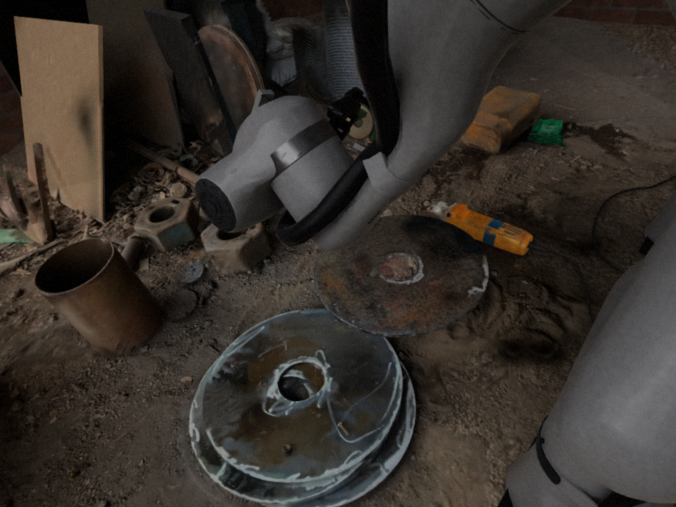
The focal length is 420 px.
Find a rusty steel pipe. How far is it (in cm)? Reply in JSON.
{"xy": [109, 324], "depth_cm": 86.1}
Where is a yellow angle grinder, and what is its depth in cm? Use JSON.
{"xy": [461, 219], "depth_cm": 105.6}
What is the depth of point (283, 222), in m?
0.51
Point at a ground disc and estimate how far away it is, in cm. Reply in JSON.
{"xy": [231, 483], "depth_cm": 65.8}
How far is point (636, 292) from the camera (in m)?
0.31
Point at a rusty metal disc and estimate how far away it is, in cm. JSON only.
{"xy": [439, 281], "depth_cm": 85.7}
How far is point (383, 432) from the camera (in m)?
0.68
